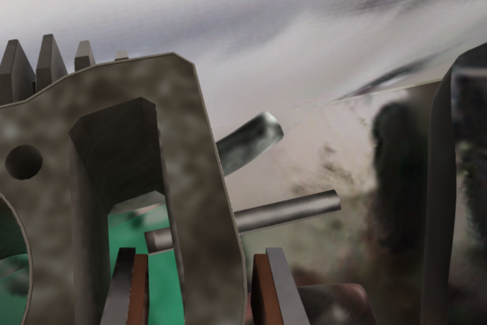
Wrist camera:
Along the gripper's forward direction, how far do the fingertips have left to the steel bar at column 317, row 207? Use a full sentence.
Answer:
In the gripper's forward direction, the gap from the tips to the steel bar at column 317, row 207 measures 77 mm.
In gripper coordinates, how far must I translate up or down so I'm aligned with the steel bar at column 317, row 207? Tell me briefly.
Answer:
The gripper should go 27 mm down.
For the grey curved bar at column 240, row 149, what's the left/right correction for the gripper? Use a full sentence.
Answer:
The left-right offset of the grey curved bar at column 240, row 149 with respect to the end effector is 19 mm right.
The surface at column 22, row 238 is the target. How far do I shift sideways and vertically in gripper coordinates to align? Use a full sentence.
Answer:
It's 58 mm left and 24 mm down in the gripper's frame.
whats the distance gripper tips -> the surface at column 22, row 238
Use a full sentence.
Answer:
The Euclidean distance from the gripper fingertips to the surface at column 22, row 238 is 82 mm.
